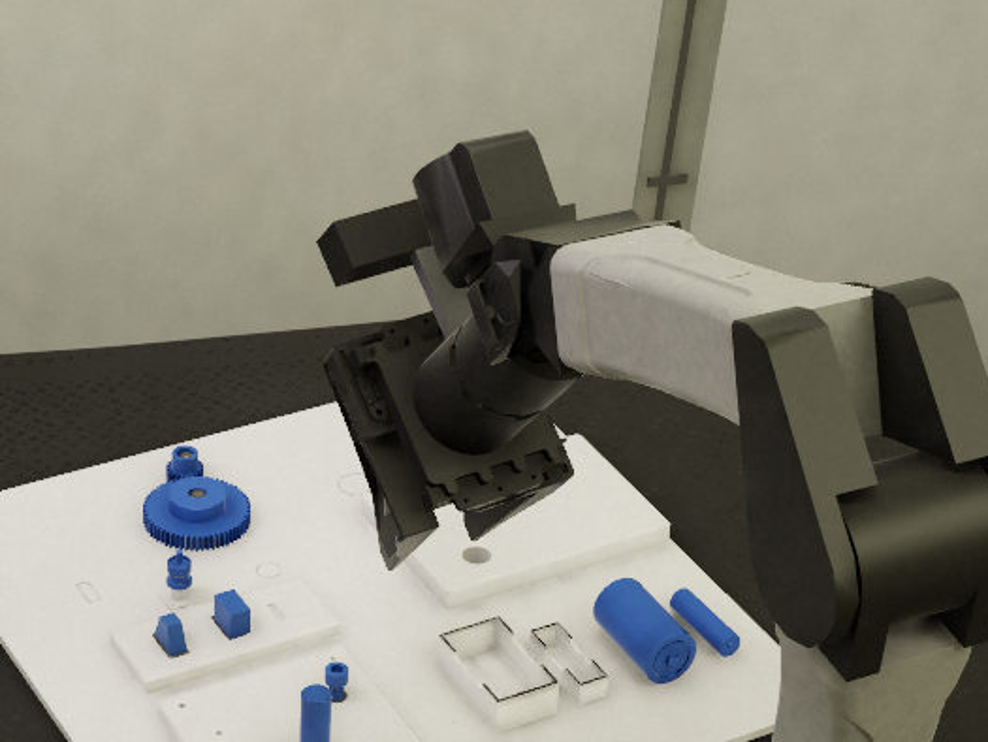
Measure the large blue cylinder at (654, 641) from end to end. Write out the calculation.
Real size: about 6.5 cm
Endpoints: (604, 587), (683, 672)
Size in pixels = sqrt((683 - 604)^2 + (672 - 587)^2) = 116 px
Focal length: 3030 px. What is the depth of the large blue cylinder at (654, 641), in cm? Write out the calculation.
Depth = focal length * real size / size in pixels = 3030 * 6.5 / 116 = 169.8 cm
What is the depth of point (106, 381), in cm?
189.8
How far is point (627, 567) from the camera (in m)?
1.760
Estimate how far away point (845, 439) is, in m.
1.133
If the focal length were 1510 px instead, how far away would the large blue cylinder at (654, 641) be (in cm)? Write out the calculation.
Depth = focal length * real size / size in pixels = 1510 * 6.5 / 116 = 84.6 cm
